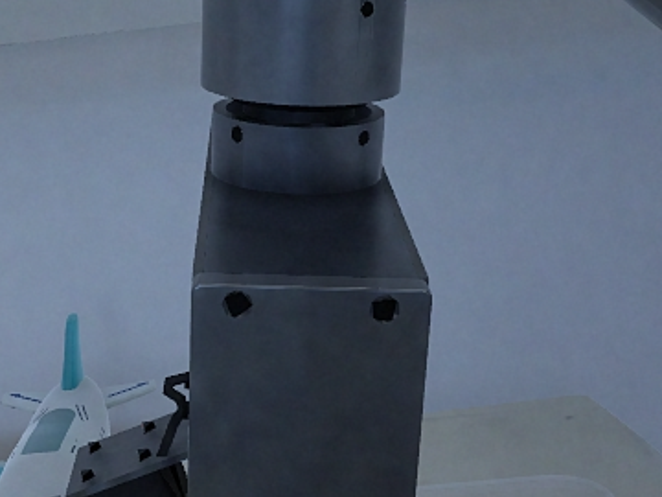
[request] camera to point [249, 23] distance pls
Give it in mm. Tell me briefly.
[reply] 276 mm.
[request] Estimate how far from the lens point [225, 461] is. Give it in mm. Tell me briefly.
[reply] It's about 239 mm away.
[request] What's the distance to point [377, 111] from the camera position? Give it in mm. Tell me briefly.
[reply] Looks like 304 mm.
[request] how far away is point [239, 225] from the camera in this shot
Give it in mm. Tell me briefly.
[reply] That's 263 mm.
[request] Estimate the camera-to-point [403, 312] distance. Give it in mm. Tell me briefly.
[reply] Looks like 232 mm.
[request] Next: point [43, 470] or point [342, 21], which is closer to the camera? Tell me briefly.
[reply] Point [342, 21] is closer to the camera.
